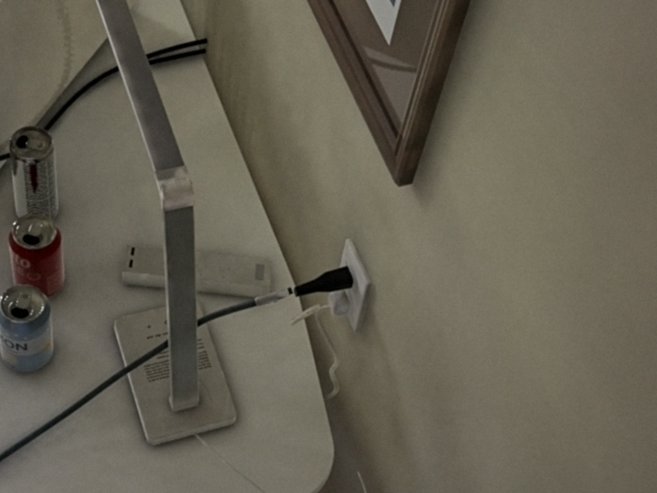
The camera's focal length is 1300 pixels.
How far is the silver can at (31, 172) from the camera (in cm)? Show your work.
True size ≈ 5.6 cm
Opposite edges: (11, 174), (55, 171)
Size in the image = √((55 − 11)² + (174 − 171)²) = 44 px
Depth = focal length × true size ÷ size in the image = 1300 × 5.6 ÷ 44 = 165.5 cm
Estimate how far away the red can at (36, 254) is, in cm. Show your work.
True size ≈ 6.4 cm
Opposite edges: (11, 257), (62, 253)
Size in the image = √((62 − 11)² + (257 − 253)²) = 51 px
Depth = focal length × true size ÷ size in the image = 1300 × 6.4 ÷ 51 = 163.1 cm
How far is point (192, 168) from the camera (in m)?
1.899
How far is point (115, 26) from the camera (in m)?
1.527
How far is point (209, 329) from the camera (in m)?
1.751
